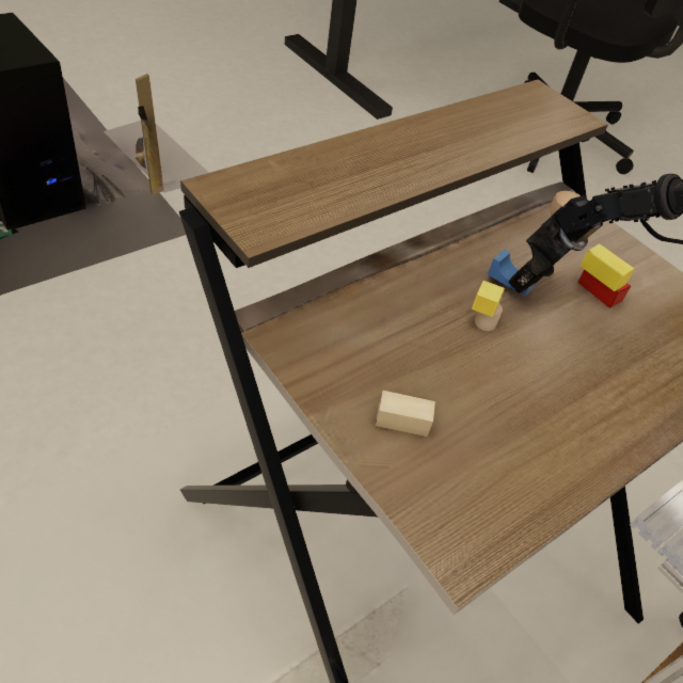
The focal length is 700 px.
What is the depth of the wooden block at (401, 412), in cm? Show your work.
Real span: about 6.2 cm
Edges: (377, 407), (433, 419)
Apparent span = sqrt((433 - 377)^2 + (419 - 407)^2) = 57 px
Distance from the camera = focal length * real span / apparent span = 700 * 6.2 / 57 = 76.1 cm
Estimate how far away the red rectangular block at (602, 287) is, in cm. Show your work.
Real span: about 6.6 cm
Edges: (580, 276), (624, 298)
Apparent span = sqrt((624 - 580)^2 + (298 - 276)^2) = 49 px
Distance from the camera = focal length * real span / apparent span = 700 * 6.6 / 49 = 94.3 cm
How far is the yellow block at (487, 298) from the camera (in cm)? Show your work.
Real span: about 4.0 cm
Edges: (481, 313), (493, 284)
Apparent span = sqrt((493 - 481)^2 + (313 - 284)^2) = 31 px
Distance from the camera = focal length * real span / apparent span = 700 * 4.0 / 31 = 90.3 cm
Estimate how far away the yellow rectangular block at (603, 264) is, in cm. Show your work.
Real span: about 6.7 cm
Edges: (586, 252), (627, 282)
Apparent span = sqrt((627 - 586)^2 + (282 - 252)^2) = 51 px
Distance from the camera = focal length * real span / apparent span = 700 * 6.7 / 51 = 92.0 cm
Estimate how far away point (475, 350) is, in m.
0.886
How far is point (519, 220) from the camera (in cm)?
108.6
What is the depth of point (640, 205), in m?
0.751
